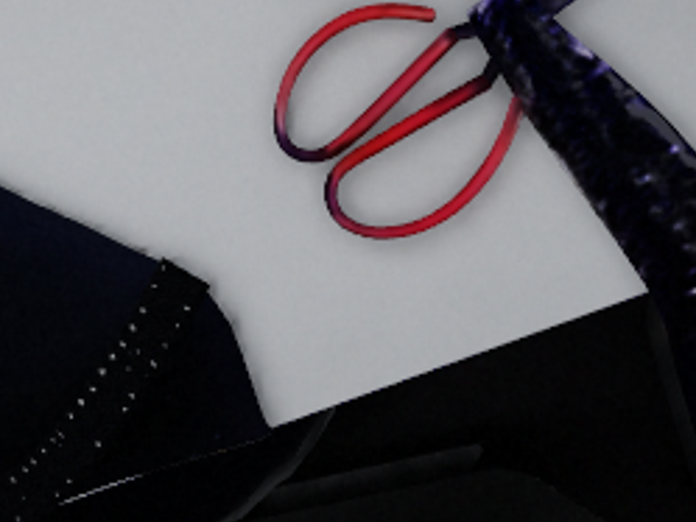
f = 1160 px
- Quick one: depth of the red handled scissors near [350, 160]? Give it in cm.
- approx. 49.6 cm
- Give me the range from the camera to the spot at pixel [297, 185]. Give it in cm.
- approx. 50.5 cm
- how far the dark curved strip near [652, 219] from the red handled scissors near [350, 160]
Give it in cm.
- approx. 13.0 cm
